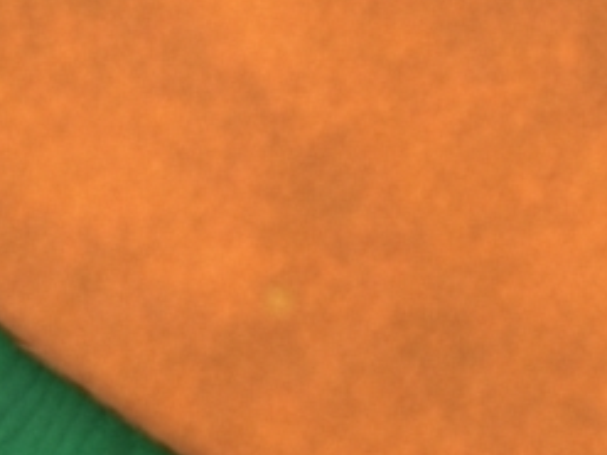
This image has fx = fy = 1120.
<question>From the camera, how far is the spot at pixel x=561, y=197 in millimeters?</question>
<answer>246</answer>
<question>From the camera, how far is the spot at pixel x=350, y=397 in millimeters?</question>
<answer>241</answer>
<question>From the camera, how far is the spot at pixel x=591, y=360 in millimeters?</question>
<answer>244</answer>
